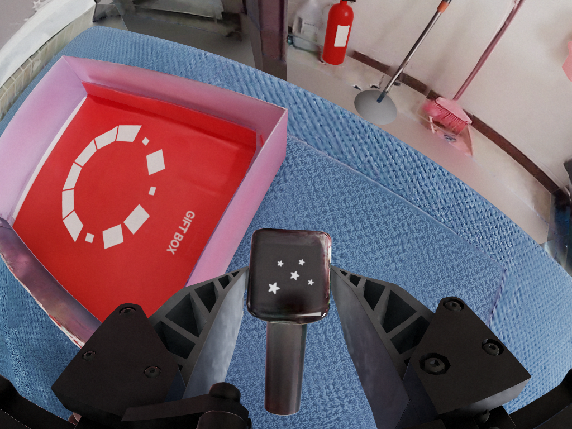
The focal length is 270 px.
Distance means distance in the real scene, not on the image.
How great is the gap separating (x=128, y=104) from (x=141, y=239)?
15.8 cm

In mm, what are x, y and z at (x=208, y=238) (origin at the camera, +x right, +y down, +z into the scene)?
(-65, 20, 219)

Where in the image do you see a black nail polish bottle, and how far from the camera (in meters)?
[287,304], 0.101 meters

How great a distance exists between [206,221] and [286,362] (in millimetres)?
154

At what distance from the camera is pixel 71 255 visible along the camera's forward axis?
21.0cm

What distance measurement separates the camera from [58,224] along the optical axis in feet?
0.720

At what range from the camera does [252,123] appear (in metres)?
0.216

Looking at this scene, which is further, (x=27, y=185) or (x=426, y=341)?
(x=27, y=185)

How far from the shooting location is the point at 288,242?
0.359 feet

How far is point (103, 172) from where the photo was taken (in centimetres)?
23.7

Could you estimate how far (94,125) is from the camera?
255 millimetres

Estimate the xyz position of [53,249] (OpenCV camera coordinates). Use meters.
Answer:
(-0.249, 0.037, 0.211)

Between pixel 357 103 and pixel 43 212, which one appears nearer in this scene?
pixel 43 212

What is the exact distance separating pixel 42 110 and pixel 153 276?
0.276 meters

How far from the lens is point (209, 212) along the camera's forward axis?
22.5 cm

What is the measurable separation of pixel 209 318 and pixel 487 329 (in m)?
0.069

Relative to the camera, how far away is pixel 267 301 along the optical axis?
0.333 feet

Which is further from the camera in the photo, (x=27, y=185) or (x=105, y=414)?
(x=27, y=185)
